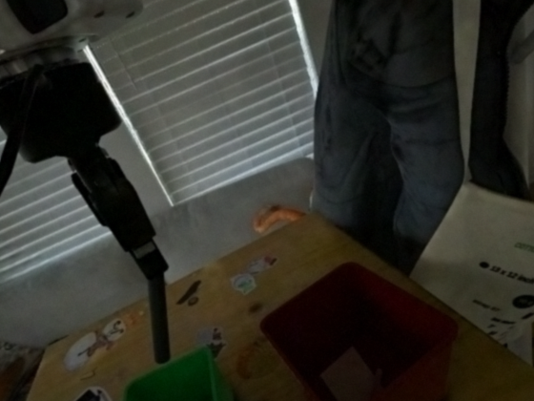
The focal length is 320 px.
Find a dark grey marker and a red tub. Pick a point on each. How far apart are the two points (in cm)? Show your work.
Dark grey marker: at (157, 307), depth ≈ 30.5 cm
Red tub: at (329, 316), depth ≈ 37.1 cm
Difference across the image ≈ 18.0 cm
Depth difference = 37.1 - 30.5 = 6.6 cm
Distance = √(difference across the image² + depth difference²) = √(18.0² + 6.6²) = 19.2 cm
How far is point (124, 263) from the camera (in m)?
1.459
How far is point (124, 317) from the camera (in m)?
0.606
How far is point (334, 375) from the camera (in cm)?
35.7
